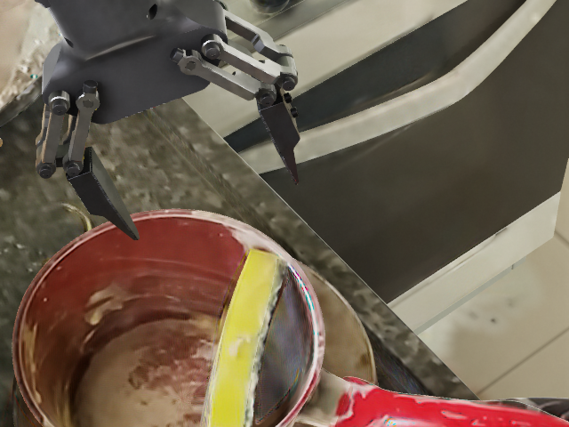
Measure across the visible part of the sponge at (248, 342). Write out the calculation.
Real size ≈ 2.7 cm
Endpoints: (220, 336), (264, 346)
Apparent size = √((264 − 220)² + (346 − 336)²) = 45 px
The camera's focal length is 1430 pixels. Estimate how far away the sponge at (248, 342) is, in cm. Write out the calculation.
Distance = focal length × real size ÷ apparent size = 1430 × 2.7 ÷ 45 = 85.8 cm
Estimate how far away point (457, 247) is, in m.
1.645
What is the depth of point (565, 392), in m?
1.881
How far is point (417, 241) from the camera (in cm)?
156.8
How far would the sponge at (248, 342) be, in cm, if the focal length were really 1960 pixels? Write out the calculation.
Distance = focal length × real size ÷ apparent size = 1960 × 2.7 ÷ 45 = 117.6 cm
